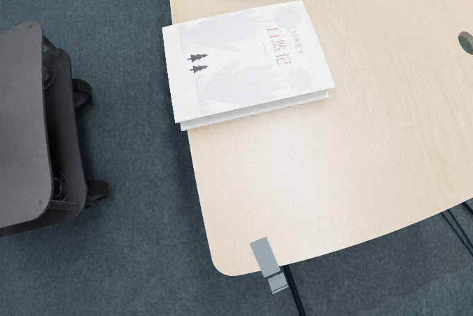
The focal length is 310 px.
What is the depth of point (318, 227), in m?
0.375
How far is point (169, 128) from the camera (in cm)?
102.6
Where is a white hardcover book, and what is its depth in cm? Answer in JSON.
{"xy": [227, 50], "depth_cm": 40.7}
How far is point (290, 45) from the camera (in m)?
0.409
